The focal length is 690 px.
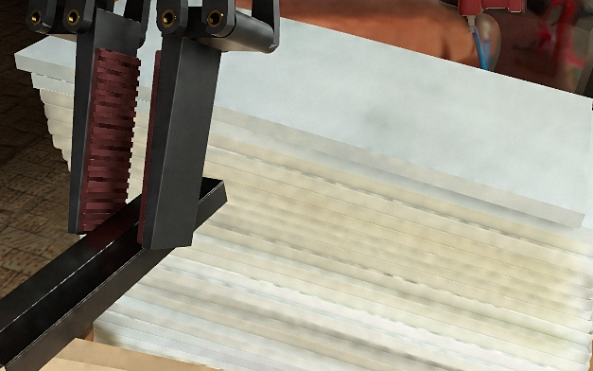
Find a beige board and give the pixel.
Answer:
(145, 364)

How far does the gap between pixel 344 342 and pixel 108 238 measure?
389 mm

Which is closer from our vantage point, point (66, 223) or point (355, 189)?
point (355, 189)

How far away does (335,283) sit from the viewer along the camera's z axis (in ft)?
1.905

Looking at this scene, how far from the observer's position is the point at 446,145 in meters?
0.517

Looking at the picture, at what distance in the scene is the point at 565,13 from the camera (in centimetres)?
138.8

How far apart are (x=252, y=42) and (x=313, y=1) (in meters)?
0.728

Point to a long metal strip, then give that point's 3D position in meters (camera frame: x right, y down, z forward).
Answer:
(27, 293), at (-0.089, 0.036, 0.237)

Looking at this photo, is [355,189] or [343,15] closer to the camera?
[355,189]

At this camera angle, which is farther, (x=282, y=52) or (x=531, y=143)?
(x=282, y=52)

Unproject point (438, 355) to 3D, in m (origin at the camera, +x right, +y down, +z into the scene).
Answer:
(0.120, 0.144, 0.577)

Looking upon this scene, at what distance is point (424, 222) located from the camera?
51.5 cm

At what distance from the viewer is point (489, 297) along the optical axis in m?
0.545

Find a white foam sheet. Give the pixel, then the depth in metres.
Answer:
[396, 93], 0.579 metres

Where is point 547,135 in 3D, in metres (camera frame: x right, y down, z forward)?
(0.203, -0.040, 0.546)

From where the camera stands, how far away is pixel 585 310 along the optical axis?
519 millimetres

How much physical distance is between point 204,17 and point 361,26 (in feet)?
2.479

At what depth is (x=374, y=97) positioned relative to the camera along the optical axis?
0.568m

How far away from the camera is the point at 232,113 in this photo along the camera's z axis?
0.529 metres

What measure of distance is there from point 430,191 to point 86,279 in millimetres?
313
